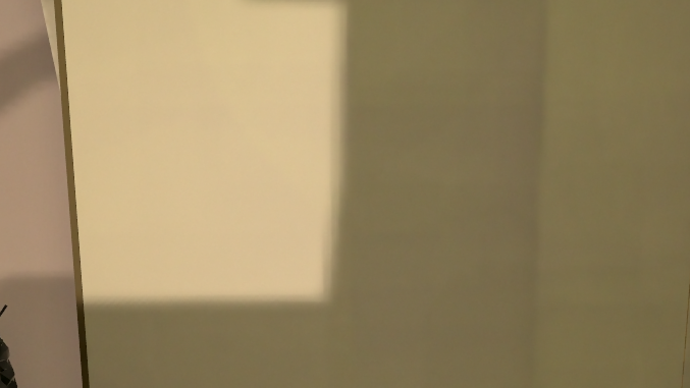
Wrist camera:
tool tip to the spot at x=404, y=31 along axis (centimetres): 0.9
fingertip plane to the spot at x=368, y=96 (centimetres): 0.8
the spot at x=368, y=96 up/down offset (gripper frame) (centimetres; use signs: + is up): 3.0
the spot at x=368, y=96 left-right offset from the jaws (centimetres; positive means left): 0.7
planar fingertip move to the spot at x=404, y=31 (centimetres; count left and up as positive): 0.3, 3.6
